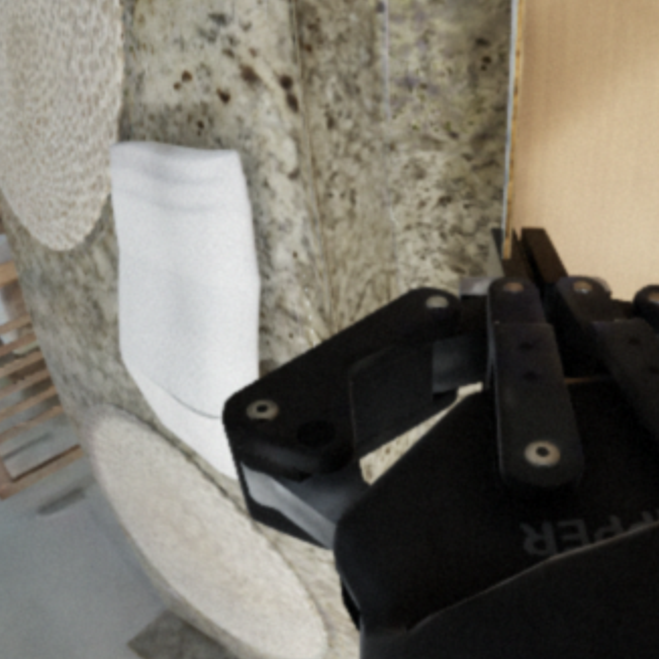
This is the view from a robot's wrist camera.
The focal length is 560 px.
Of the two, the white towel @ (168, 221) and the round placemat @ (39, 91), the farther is the round placemat.
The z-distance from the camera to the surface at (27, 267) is 59.7 centimeters.
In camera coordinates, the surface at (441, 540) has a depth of 7.2 centimeters.
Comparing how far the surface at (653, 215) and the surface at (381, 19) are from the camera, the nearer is the surface at (653, 215).
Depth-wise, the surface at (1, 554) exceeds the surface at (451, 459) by 96.2 centimeters.
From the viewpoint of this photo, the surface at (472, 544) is 7.1 centimeters away.
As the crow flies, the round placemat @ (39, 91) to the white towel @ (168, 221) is 23.9 centimeters.
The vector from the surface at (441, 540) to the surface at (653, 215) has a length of 14.8 centimeters.
